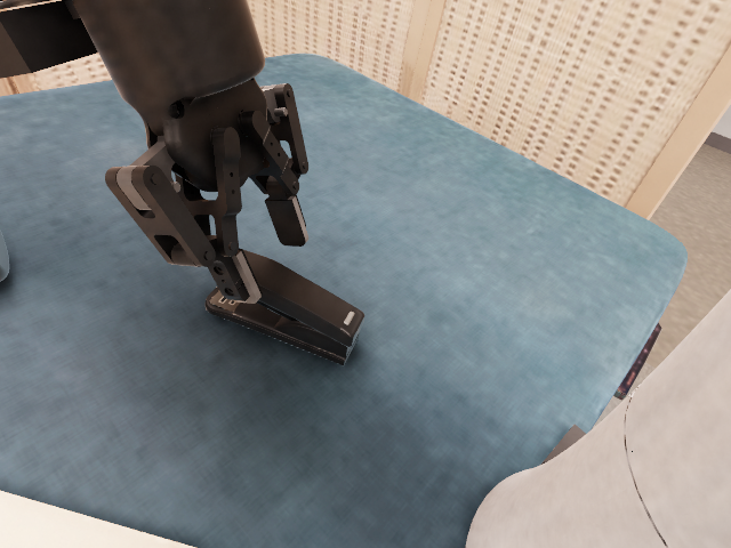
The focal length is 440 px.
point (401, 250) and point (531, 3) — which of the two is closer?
point (401, 250)

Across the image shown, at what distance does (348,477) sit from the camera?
268mm

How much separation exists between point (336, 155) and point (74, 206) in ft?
0.927

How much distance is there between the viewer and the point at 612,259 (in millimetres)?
473

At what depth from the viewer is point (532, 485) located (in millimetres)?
219

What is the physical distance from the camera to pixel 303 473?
0.267 m

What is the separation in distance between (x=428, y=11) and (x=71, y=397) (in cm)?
78.6

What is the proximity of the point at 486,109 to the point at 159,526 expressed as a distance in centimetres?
72.5

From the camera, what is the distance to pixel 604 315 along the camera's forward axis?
0.405 m

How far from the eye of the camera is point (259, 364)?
318 mm

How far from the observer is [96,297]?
1.125 feet

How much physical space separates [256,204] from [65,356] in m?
0.218

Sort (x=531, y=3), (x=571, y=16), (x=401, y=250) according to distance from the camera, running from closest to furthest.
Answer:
(x=401, y=250), (x=571, y=16), (x=531, y=3)

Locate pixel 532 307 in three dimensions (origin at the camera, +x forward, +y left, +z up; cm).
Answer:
(40.0, -15.4, -3.1)

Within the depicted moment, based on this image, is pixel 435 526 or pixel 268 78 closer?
pixel 435 526

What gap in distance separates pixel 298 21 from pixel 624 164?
28.59 inches

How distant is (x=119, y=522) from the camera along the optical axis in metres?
0.237

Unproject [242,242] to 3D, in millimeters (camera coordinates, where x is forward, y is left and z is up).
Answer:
(411, 113, 29)

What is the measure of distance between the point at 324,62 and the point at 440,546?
77.2 centimetres

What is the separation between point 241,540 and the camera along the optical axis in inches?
9.35

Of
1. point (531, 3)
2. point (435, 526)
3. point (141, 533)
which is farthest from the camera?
point (531, 3)

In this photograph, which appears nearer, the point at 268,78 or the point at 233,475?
the point at 233,475

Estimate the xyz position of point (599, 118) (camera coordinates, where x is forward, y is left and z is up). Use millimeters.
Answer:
(597, -323, 215)
